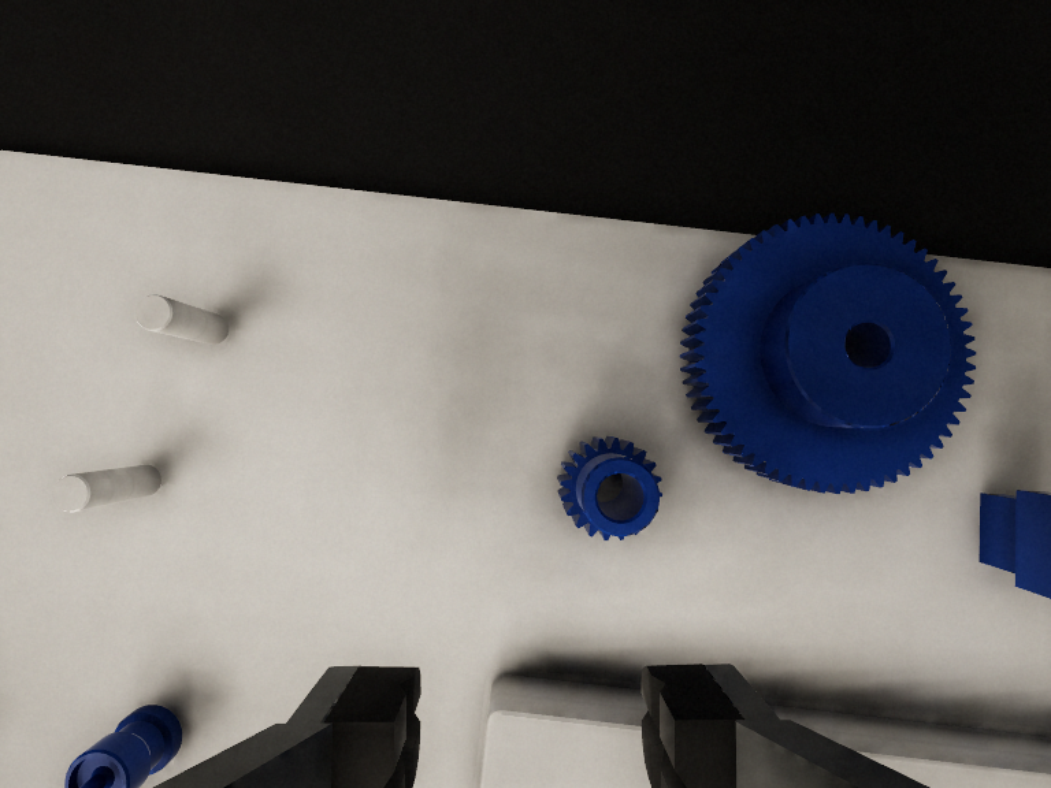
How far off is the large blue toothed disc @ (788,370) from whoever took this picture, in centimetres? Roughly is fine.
10 centimetres.
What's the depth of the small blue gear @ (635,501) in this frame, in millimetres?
99 millimetres.
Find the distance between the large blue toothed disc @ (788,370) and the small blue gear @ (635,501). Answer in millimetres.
41 millimetres.
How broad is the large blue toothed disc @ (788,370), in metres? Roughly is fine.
0.06 metres.
